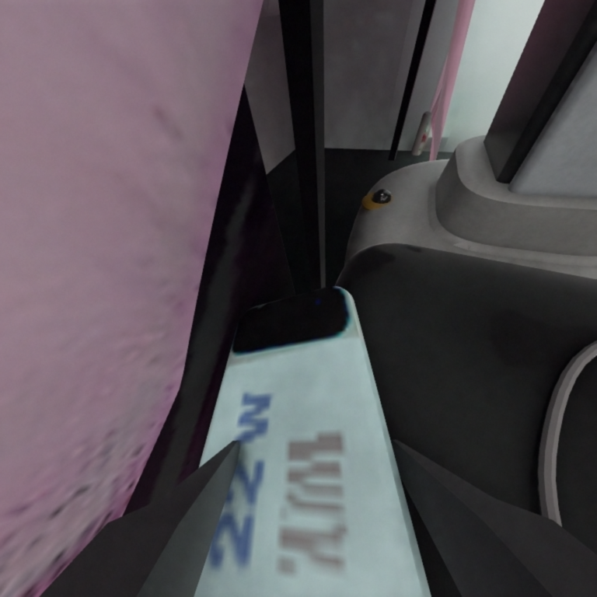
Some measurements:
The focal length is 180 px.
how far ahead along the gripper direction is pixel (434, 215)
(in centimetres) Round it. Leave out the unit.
24

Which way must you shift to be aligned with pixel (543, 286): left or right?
right

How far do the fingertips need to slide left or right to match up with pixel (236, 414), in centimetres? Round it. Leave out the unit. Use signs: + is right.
-3

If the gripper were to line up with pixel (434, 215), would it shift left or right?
right

